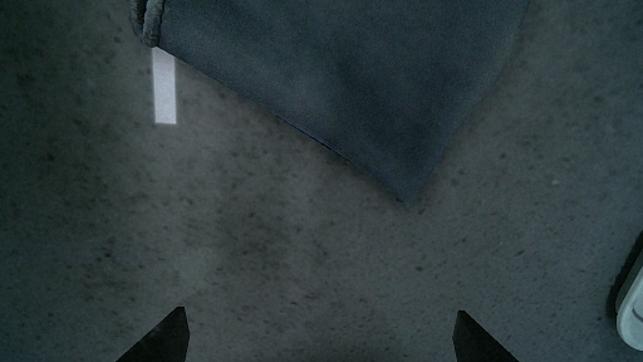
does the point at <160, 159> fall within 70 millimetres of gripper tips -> Nope.
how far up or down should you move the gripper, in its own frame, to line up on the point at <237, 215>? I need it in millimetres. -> 31 millimetres down.
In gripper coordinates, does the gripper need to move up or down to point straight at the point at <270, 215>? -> Down.
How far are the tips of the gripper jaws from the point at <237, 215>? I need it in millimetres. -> Approx. 111 millimetres.
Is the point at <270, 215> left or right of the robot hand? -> Left.
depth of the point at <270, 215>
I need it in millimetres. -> Approx. 205 millimetres.
